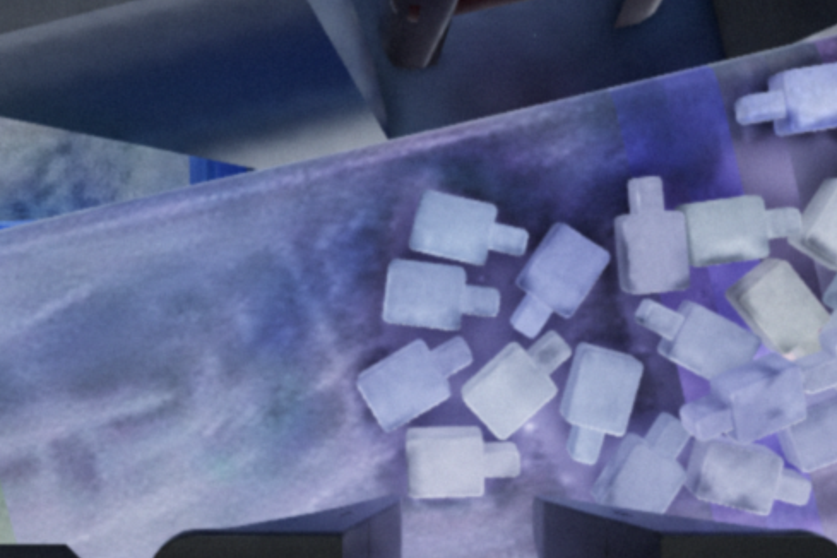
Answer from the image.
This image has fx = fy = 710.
Question: Which of the small whitish block near column 509, row 384 and the surface at column 654, row 177 has the smaller distance to the fingertips?
Answer: The hand is nearer to either the small whitish block near column 509, row 384 or the surface at column 654, row 177, and that one is the small whitish block near column 509, row 384.

Question: Operator question: how far should I jog the arm left/right and up/down to center on the surface at column 440, row 276?
Answer: Centering the claw on the surface at column 440, row 276 means moving it 0.2 inches to the left and 2.2 inches up.

Question: How far does the hand need to go straight ahead to be even with the surface at column 464, row 247?
Answer: The surface at column 464, row 247 lies ahead of the gripper tips, along the gripper axis, by 0.9 inches.

